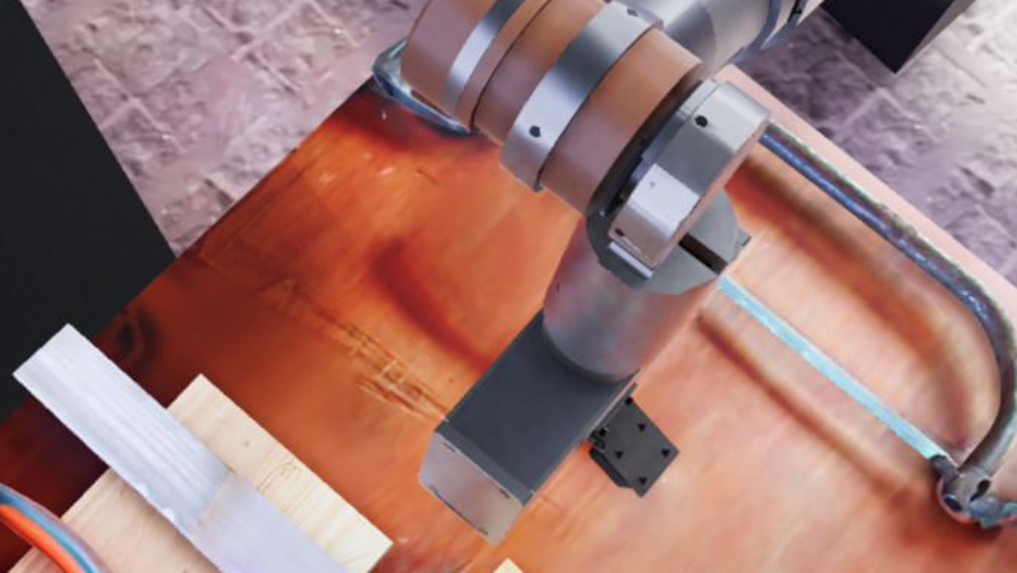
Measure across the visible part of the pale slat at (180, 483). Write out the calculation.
Actual size ~ 4.4 cm
Endpoints: (155, 510), (212, 450)
Size in pixels = sqrt((212 - 155)**2 + (510 - 450)**2) = 83 px
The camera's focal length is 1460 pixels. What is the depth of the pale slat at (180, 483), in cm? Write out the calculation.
Depth = focal length * actual size / size in pixels = 1460 * 4.4 / 83 = 77.4 cm
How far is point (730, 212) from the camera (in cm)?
46.2
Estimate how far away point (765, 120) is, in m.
0.41
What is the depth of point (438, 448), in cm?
55.8
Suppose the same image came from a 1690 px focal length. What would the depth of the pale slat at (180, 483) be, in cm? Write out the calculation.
Depth = focal length * actual size / size in pixels = 1690 * 4.4 / 83 = 89.6 cm
